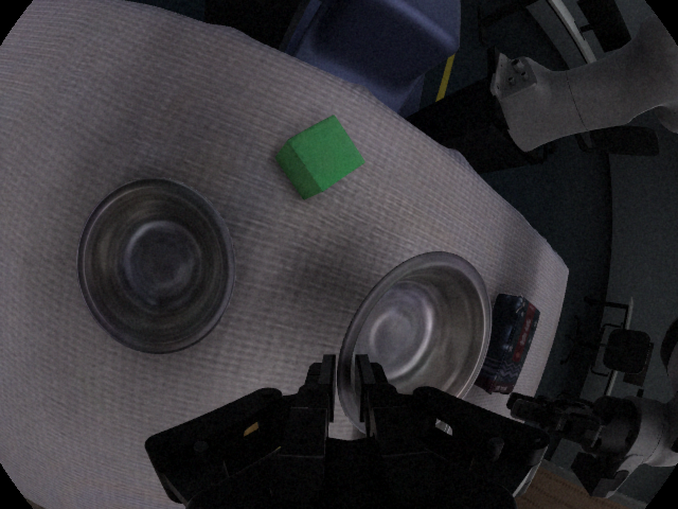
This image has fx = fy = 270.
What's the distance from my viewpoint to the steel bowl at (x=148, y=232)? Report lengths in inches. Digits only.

7.9

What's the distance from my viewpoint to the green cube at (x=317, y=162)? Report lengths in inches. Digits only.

8.3

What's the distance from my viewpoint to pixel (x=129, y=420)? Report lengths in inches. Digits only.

7.4

